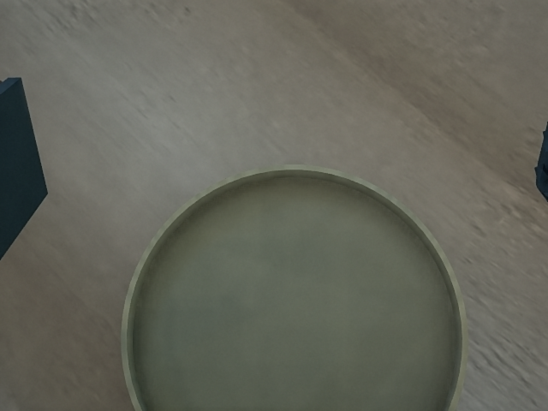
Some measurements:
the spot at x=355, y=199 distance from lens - 10.4 centimetres
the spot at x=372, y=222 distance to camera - 10.3 centimetres
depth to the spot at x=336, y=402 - 9.5 centimetres
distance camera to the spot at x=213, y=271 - 10.1 centimetres
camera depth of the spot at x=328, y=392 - 9.5 centimetres
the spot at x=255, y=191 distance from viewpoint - 10.5 centimetres
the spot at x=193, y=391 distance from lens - 9.6 centimetres
